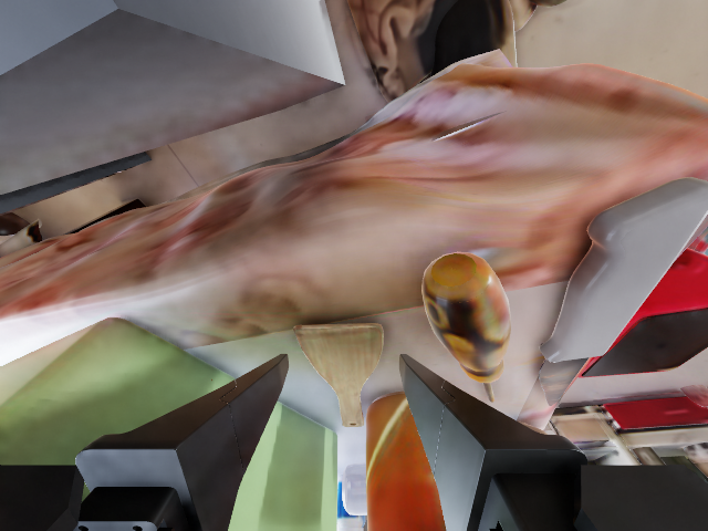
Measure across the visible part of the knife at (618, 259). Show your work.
Actual span ≈ 11.2 cm
Endpoints: (545, 357), (680, 178)
Span in pixels = √((680 - 545)² + (357 - 178)²) = 224 px
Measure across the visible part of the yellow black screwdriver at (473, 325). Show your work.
Actual span ≈ 3.1 cm
Endpoints: (441, 342), (509, 307)
Span in pixels = √((509 - 441)² + (342 - 307)²) = 76 px
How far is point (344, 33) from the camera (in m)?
0.37
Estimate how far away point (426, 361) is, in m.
0.17
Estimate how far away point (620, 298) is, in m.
0.10
